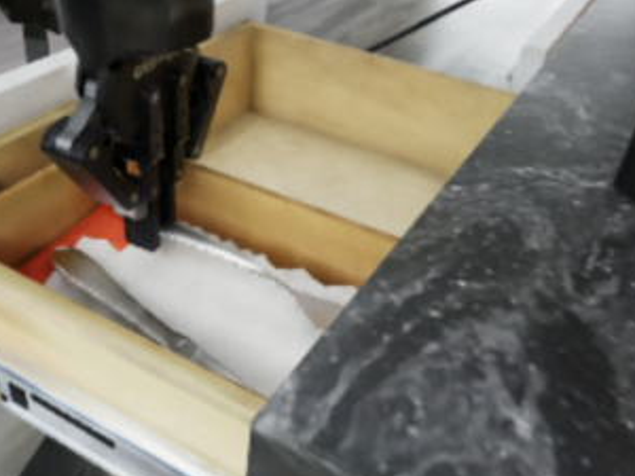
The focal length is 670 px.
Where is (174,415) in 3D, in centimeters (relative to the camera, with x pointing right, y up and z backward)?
(-5.8, -7.2, -26.2)

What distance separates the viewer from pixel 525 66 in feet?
1.809

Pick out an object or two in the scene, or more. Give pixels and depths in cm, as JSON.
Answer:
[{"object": "butter knife", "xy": [70, 269], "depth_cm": 38.6}]

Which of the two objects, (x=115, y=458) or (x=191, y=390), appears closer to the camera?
(x=191, y=390)

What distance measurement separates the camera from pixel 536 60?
54.6 cm

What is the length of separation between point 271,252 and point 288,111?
0.229 metres

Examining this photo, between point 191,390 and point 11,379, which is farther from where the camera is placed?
point 11,379

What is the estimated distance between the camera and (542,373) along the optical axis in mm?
175

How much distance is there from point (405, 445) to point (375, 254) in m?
0.239

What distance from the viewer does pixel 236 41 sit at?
1.882 feet

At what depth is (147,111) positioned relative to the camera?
13.12 inches

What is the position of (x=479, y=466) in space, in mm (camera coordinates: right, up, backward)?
(35, -51, -148)

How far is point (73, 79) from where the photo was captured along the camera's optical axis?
43.4 cm

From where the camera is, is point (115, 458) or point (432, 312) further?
point (115, 458)

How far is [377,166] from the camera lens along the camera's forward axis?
1.883ft

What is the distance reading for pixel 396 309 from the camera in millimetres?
189

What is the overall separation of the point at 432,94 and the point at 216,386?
0.362m

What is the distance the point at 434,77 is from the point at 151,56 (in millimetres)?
288
